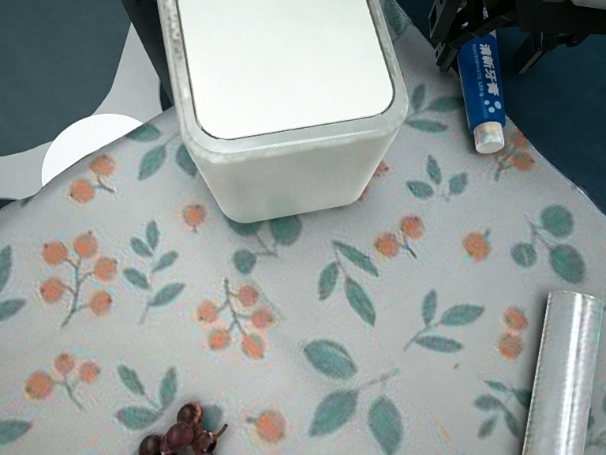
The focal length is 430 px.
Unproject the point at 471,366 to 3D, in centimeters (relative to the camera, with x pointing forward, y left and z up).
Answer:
(36.7, -14.3, -11.8)

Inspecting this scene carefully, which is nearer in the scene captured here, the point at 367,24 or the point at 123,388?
the point at 367,24

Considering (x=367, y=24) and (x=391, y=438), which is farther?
(x=391, y=438)

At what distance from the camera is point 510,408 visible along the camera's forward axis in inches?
14.17

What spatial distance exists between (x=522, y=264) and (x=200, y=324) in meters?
0.292

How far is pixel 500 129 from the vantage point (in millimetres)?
391

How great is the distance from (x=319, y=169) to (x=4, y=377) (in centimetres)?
30.7

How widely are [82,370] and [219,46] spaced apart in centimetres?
27.8

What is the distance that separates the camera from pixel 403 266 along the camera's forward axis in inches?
15.19

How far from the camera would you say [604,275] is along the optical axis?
0.391 meters

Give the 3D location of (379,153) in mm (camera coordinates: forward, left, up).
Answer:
(286, -51, 49)

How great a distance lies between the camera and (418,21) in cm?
45.1

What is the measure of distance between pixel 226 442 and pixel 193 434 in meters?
0.030

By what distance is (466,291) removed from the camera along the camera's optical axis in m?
0.382

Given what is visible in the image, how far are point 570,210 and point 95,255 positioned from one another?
0.435 m

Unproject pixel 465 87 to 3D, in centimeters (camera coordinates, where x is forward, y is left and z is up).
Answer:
(41.3, -15.5, 13.4)

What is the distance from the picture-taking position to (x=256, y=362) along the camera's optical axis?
361mm

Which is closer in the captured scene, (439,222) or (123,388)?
(123,388)

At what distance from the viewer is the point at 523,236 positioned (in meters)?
0.397

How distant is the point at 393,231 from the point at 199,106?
0.701 feet

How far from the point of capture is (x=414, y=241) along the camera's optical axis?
392mm
